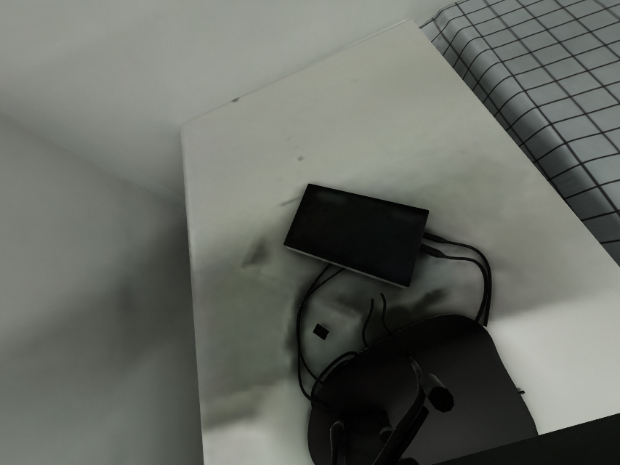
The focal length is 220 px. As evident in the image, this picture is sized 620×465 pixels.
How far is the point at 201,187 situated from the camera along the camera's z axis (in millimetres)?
460

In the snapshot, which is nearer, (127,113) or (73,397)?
(73,397)

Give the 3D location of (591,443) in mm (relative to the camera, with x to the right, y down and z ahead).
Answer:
(185, 139, 146)

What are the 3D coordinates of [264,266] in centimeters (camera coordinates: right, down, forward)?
(-7.8, 5.8, 37.2)

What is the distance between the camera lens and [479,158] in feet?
1.14

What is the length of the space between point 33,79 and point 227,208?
0.42m

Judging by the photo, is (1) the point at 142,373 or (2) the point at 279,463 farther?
(1) the point at 142,373

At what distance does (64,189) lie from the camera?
0.48 m

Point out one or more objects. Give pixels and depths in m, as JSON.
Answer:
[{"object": "black case", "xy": [332, 225], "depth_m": 0.334}]

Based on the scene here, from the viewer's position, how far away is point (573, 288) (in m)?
0.27

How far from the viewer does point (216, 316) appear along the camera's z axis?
36.2 cm

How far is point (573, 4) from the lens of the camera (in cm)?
41.4

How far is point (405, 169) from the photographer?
370mm

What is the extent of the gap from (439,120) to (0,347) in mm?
798

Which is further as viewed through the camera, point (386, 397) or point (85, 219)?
point (85, 219)

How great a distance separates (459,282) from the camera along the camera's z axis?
300 millimetres

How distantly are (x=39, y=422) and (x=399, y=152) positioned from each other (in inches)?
28.99

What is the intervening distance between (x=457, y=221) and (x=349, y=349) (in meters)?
0.24
